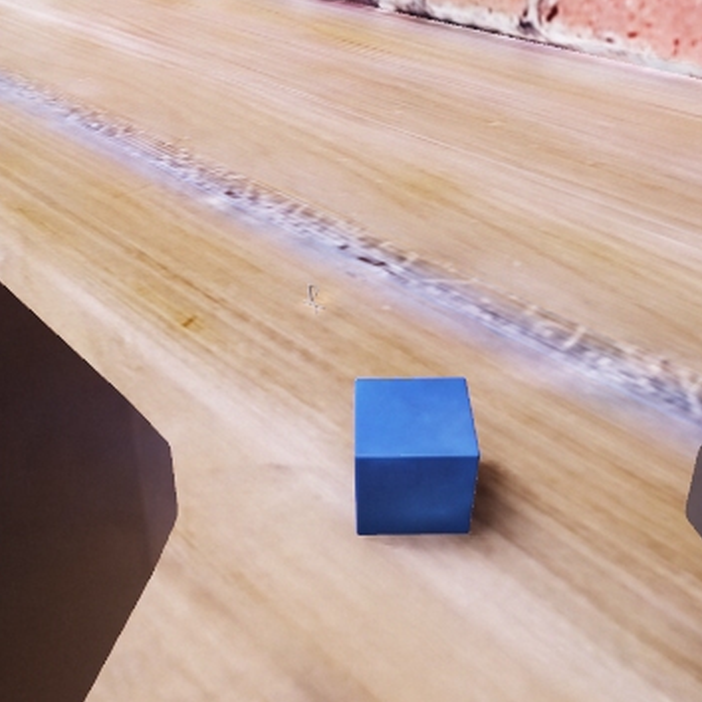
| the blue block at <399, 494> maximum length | 3 cm |
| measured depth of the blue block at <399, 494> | 15 cm |
